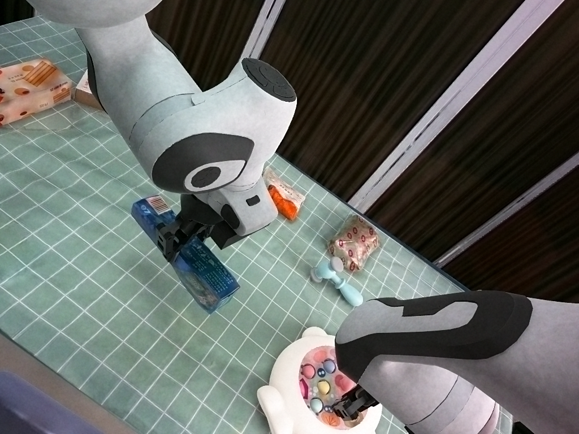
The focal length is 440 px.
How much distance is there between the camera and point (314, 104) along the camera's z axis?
1.20 metres

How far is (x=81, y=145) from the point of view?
86.8cm

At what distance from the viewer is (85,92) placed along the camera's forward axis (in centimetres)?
91.1

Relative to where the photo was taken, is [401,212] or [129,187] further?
[401,212]

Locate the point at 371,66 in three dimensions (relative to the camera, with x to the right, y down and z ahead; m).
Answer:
(0.199, -0.367, 1.071)

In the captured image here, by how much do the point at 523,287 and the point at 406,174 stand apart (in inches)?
19.15

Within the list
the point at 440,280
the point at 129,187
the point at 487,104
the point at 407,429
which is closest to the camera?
the point at 407,429

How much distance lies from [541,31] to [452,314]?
0.78 metres

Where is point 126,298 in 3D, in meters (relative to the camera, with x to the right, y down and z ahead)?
(-0.270, 0.134, 0.727)

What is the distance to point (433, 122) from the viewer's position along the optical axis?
1.04 meters

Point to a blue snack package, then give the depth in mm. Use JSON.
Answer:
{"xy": [216, 277], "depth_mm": 659}

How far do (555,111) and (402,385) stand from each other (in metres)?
0.93

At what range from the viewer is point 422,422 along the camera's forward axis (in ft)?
1.45

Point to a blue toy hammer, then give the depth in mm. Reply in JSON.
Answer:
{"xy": [356, 296], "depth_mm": 920}

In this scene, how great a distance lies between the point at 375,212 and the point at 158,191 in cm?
65.7

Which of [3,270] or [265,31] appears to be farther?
[265,31]

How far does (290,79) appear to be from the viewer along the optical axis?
1210 mm

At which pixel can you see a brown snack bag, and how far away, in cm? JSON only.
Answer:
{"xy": [355, 247], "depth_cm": 99.2}

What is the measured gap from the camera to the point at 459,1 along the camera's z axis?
0.91 m

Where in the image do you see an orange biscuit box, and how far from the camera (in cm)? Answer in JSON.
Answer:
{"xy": [23, 101], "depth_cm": 82.2}

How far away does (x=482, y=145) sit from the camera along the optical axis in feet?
3.69
